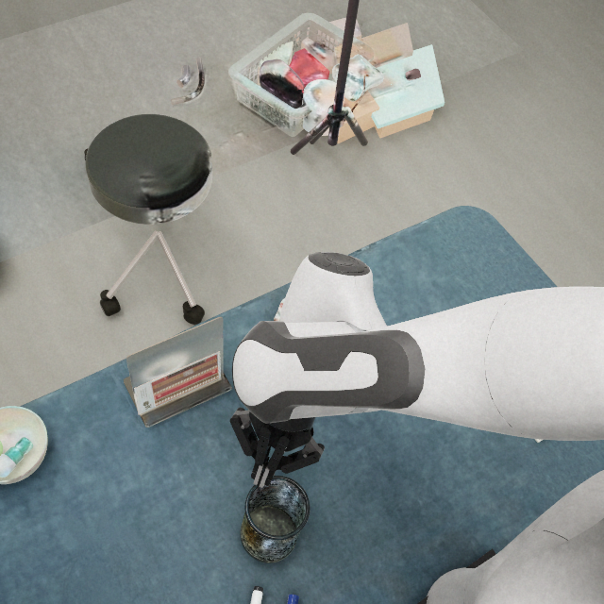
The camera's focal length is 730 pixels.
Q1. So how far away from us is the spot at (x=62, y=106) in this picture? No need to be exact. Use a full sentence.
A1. The camera is separated from the spot at (x=62, y=106) by 244 cm.

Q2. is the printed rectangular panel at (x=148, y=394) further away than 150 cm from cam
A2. no

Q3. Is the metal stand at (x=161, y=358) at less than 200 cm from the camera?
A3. yes

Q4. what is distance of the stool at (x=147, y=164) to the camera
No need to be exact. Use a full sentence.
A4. The depth of the stool at (x=147, y=164) is 173 cm.

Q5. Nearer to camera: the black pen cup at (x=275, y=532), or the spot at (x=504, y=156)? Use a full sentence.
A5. Comparing the black pen cup at (x=275, y=532) with the spot at (x=504, y=156), the nearer to the camera is the black pen cup at (x=275, y=532).

